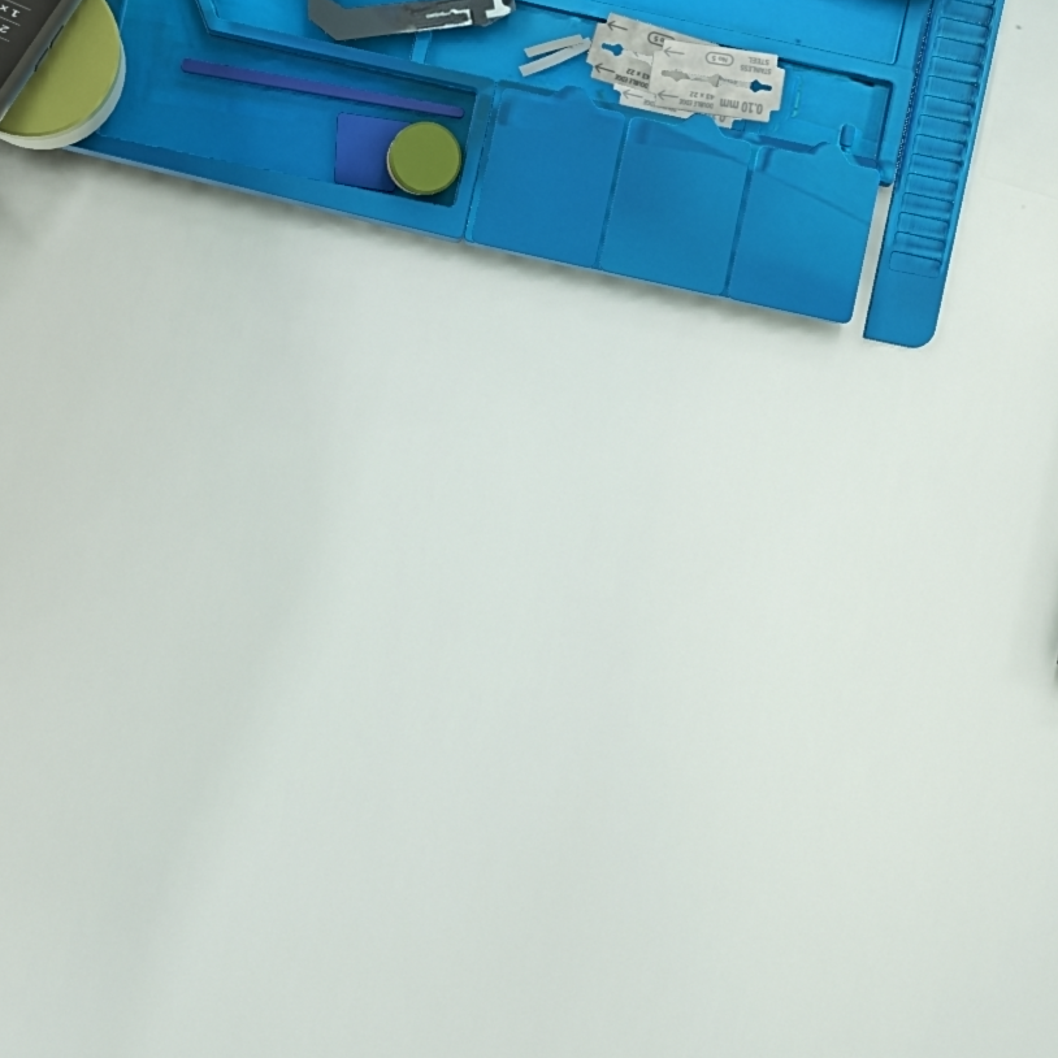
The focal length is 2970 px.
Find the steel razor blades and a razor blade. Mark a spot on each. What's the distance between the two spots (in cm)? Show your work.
Steel razor blades: at (645, 44), depth ≈ 95.6 cm
Razor blade: at (699, 55), depth ≈ 95.5 cm
Offset across the image ≈ 1.8 cm
Depth offset = 95.6 - 95.5 = 0.1 cm
Total distance = √(offset across the image² + depth offset²) = √(1.8² + 0.1²) = 1.8 cm
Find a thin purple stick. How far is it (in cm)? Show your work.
Pixel: (187, 65)
Edges: (182, 64), (463, 115)
Span in pixels = √((463 - 182)² + (115 - 64)²) = 286 px
Physical span ≈ 9.2 cm
Distance from the camera = focal length × physical span / span in pixels = 2970 × 9.2 / 286 = 95.5 cm
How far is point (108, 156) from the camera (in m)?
0.948
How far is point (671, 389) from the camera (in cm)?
95.9
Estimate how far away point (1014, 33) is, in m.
0.967
